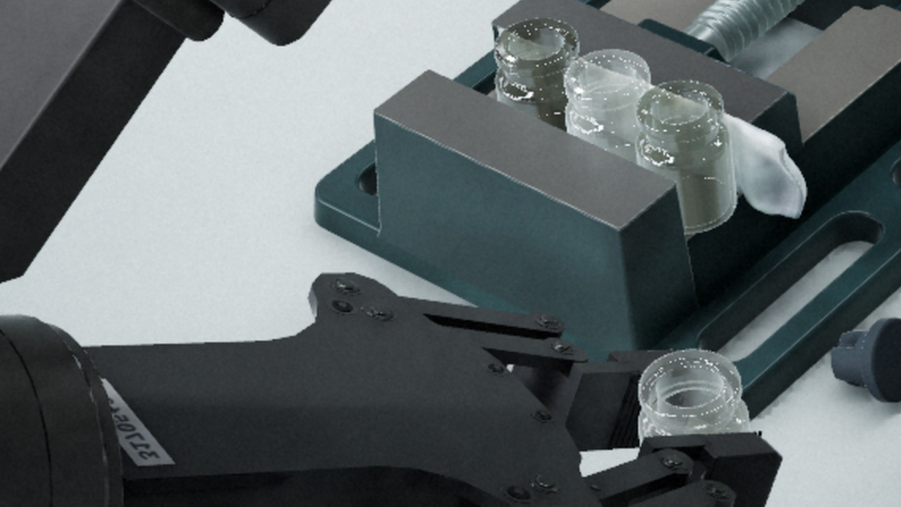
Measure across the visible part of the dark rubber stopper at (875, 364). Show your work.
Real span ≈ 1.7 cm
Opposite edges: (875, 322), (875, 398)
Span in pixels = 398 − 322 = 76 px
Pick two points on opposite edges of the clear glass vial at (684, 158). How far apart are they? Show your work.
Real span ≈ 3.5 cm
Opposite edges: (676, 81), (693, 232)
Span in pixels = √((693 − 676)² + (232 − 81)²) = 152 px
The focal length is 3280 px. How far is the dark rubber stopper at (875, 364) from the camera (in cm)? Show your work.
Depth = focal length × real span ÷ span in pixels = 3280 × 1.7 ÷ 76 = 73.4 cm
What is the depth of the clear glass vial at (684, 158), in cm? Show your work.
Depth = focal length × real span ÷ span in pixels = 3280 × 3.5 ÷ 152 = 75.5 cm
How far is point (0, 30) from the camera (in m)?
0.51
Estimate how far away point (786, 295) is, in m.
0.77
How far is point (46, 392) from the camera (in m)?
0.53
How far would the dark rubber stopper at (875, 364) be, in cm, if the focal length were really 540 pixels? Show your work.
Depth = focal length × real span ÷ span in pixels = 540 × 1.7 ÷ 76 = 12.1 cm
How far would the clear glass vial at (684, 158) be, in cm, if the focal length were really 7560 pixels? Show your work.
Depth = focal length × real span ÷ span in pixels = 7560 × 3.5 ÷ 152 = 174.1 cm
